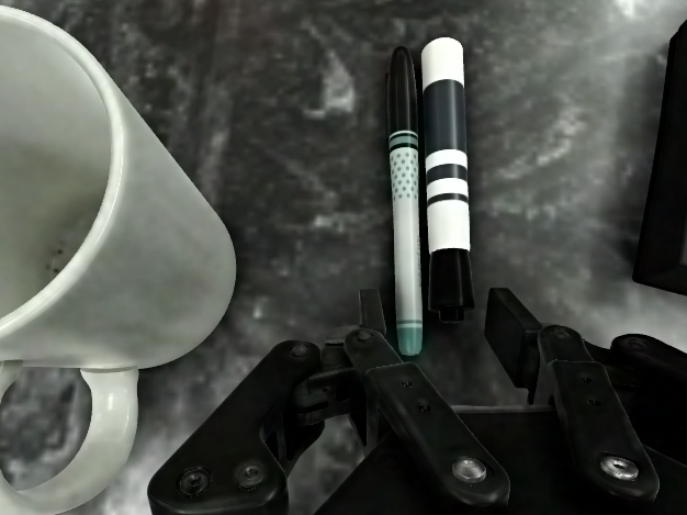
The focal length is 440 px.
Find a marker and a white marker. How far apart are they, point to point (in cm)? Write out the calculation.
Marker: pixel (452, 202), depth ≈ 17.4 cm
White marker: pixel (406, 310), depth ≈ 17.3 cm
Difference across the image ≈ 4.6 cm
Depth difference = 17.4 - 17.3 = 0.1 cm
Distance = √(difference across the image² + depth difference²) = √(4.6² + 0.1²) = 4.6 cm
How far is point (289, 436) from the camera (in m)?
0.120
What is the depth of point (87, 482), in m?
0.132
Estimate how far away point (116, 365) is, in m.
0.149
